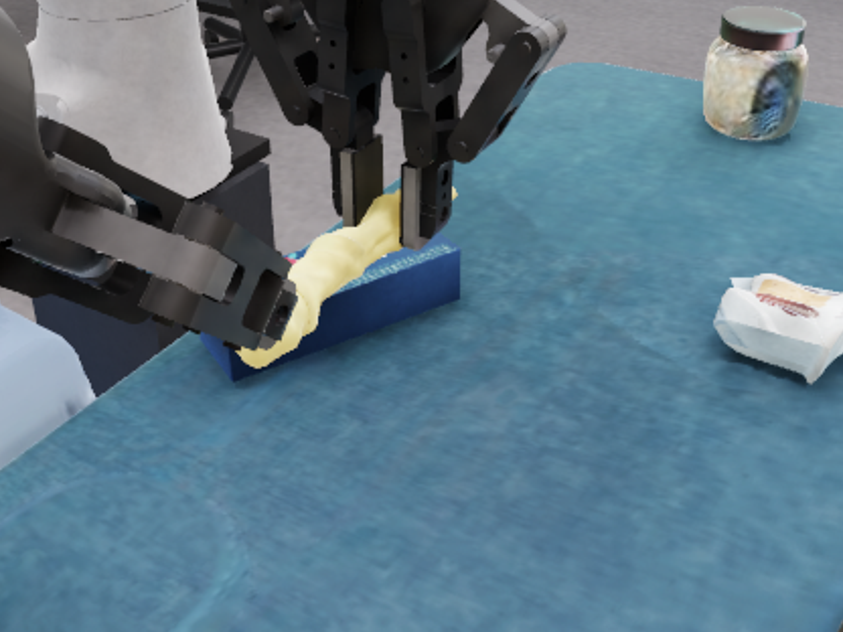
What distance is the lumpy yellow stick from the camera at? Around 15.6 inches.
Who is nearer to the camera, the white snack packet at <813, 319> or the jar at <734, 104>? That's the white snack packet.
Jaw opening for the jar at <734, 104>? roughly 3.2 inches
